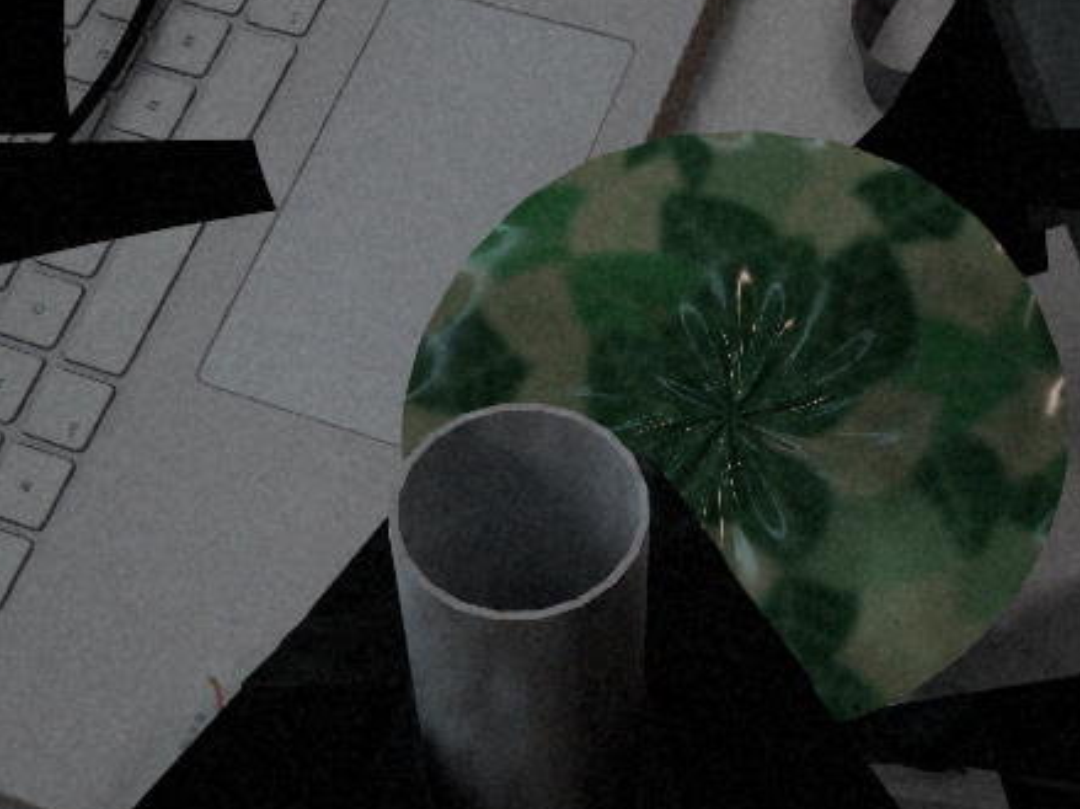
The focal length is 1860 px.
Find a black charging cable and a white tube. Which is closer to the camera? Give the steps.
Black charging cable: pixel (87, 102), depth ≈ 42.4 cm
White tube: pixel (532, 537), depth ≈ 9.2 cm
Comparison: 9.2 < 42.4
Closer: white tube
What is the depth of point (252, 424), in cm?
39.2
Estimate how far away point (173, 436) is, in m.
0.393
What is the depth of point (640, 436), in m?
0.260
